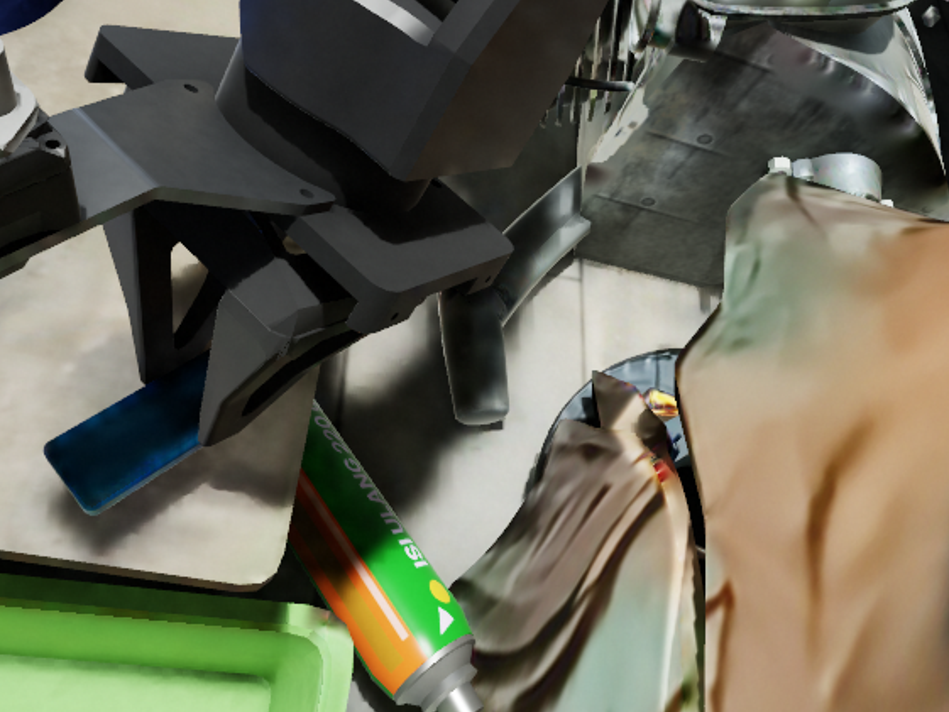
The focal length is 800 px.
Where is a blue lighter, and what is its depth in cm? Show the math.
Position in the image: (154, 410)
Endpoints: (124, 397), (166, 470)
Span in the image = sqrt((166 - 124)^2 + (470 - 397)^2) = 84 px
Real span ≈ 2.5 cm
Distance from the camera = focal length * real span / span in the image = 800 * 2.5 / 84 = 23.8 cm
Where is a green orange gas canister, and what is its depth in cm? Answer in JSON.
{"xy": [394, 604], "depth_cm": 39.1}
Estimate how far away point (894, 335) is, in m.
0.32
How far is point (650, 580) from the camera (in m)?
0.34
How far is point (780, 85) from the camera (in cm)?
46.2
